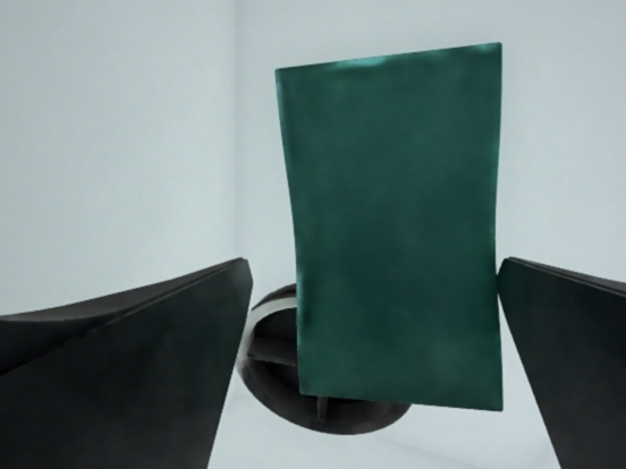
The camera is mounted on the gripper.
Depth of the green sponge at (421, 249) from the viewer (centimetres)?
13.0 cm
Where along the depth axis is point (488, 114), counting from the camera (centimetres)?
11.7 cm
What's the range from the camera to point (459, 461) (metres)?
0.221 m
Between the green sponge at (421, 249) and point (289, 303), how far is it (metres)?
0.064 m
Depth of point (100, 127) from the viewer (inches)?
4.2 in
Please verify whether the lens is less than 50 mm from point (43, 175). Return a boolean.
false
